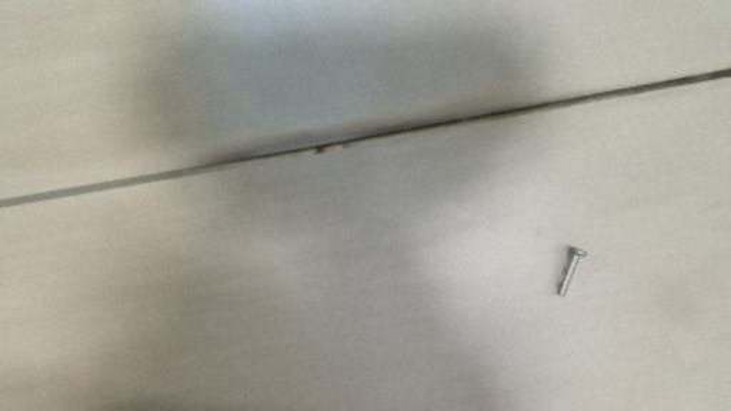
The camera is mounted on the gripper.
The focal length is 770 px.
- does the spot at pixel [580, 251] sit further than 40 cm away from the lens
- No.
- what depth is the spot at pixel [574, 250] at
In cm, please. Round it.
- Approximately 20 cm.
